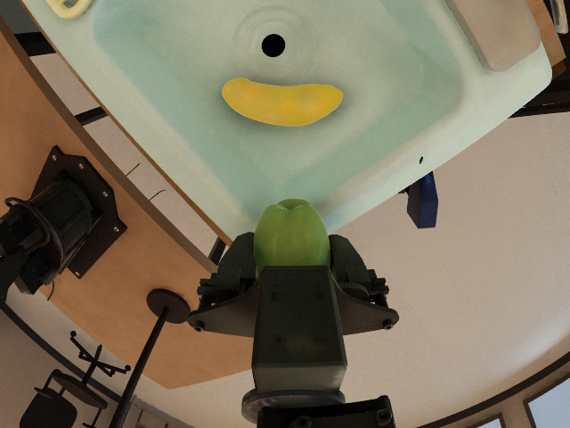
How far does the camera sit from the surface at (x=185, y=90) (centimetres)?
19.6 cm
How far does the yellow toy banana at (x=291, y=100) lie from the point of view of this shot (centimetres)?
17.7 cm
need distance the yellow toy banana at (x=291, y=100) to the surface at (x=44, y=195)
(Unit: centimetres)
31.5 cm
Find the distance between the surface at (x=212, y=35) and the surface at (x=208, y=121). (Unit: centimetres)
6.8 cm
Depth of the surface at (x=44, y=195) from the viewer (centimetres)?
26.3 cm
